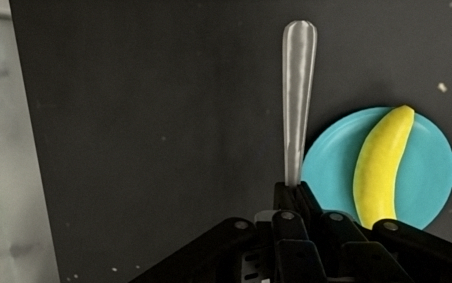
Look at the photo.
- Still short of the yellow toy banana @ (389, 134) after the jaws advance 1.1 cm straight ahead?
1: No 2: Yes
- 2
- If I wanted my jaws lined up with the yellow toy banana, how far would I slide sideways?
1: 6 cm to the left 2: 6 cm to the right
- 2
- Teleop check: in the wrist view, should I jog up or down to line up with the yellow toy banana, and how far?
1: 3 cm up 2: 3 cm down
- 1
